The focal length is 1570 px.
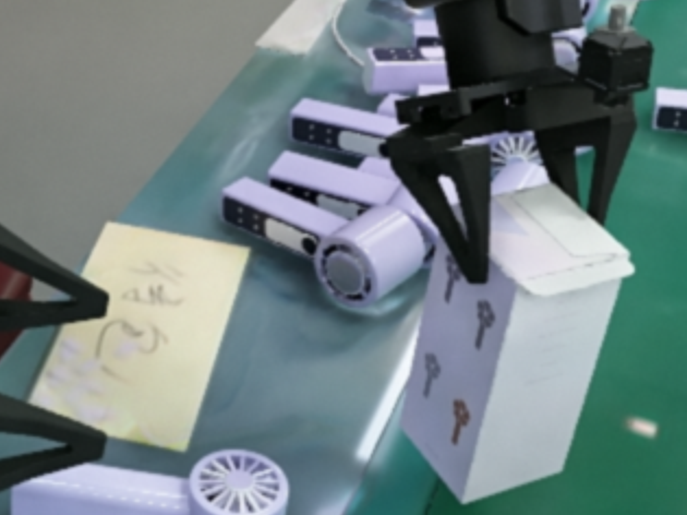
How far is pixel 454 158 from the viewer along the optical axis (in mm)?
785

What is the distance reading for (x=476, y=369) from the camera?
0.852 meters

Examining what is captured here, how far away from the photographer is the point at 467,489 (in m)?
0.889

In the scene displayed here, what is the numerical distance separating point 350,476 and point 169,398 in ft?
0.423

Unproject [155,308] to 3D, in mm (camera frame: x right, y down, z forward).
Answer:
(-129, 35, 1079)

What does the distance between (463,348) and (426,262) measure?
11.53 inches

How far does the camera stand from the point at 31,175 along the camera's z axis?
8.194ft

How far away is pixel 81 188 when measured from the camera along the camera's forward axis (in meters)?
2.487

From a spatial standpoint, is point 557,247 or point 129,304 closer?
point 557,247

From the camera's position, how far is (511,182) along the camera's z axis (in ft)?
3.839

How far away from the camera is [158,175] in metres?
1.214

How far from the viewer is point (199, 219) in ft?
3.855

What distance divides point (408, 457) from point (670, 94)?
521 millimetres

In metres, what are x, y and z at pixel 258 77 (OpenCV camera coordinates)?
(-0.073, -0.155, 1.356)

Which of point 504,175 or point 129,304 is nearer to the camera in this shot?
point 129,304

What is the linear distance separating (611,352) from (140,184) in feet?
4.929

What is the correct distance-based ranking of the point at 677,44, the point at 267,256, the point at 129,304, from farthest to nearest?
the point at 677,44
the point at 267,256
the point at 129,304
